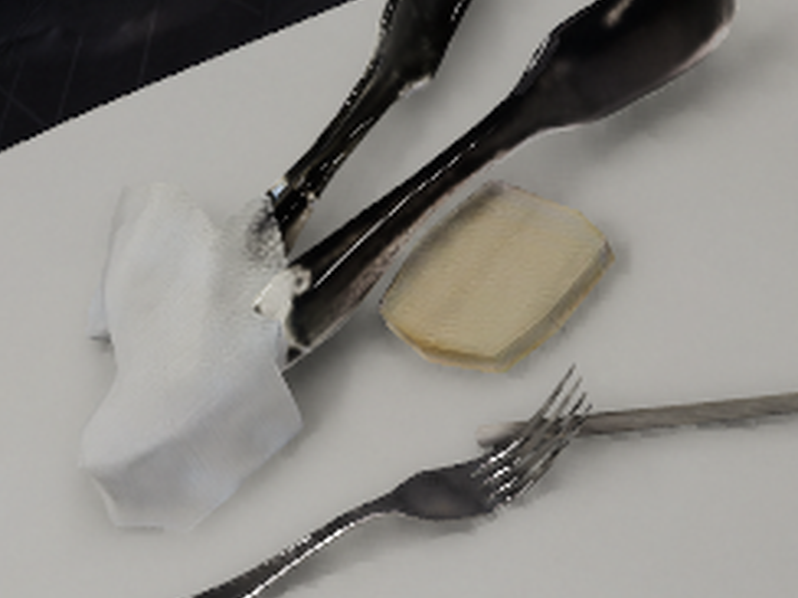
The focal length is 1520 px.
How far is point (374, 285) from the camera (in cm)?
54.0
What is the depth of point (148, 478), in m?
0.52
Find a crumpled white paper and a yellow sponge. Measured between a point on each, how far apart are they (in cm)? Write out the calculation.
Crumpled white paper: pixel (155, 413), depth ≈ 51.5 cm
Yellow sponge: pixel (449, 302), depth ≈ 51.9 cm
Gap in the image plane ≈ 10.7 cm
Depth gap = 51.9 - 51.5 = 0.4 cm
Total distance = √(gap in the image plane² + depth gap²) = √(10.7² + 0.4²) = 10.7 cm
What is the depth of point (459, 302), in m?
0.52
